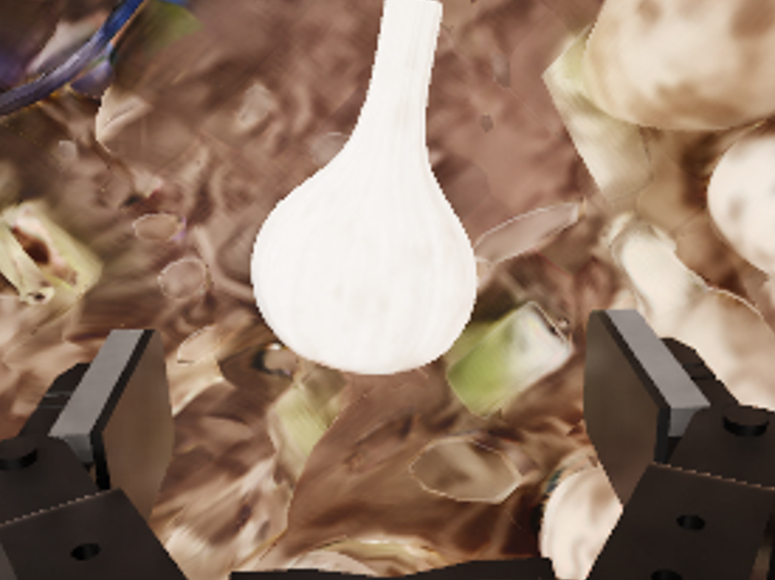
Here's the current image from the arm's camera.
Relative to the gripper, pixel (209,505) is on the left.
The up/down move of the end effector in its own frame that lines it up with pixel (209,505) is 7 cm down.
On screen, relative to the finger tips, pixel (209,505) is lower.
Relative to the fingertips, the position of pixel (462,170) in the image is higher.
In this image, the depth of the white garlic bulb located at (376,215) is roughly 19 cm.
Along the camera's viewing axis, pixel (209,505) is 24 cm out.
